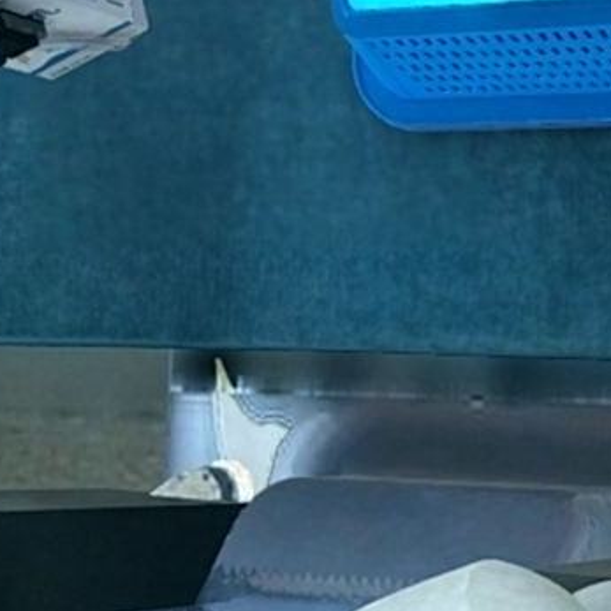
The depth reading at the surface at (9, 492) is 5.0 feet.
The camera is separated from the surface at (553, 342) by 3.6 feet.
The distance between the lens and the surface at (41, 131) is 4.1 feet.
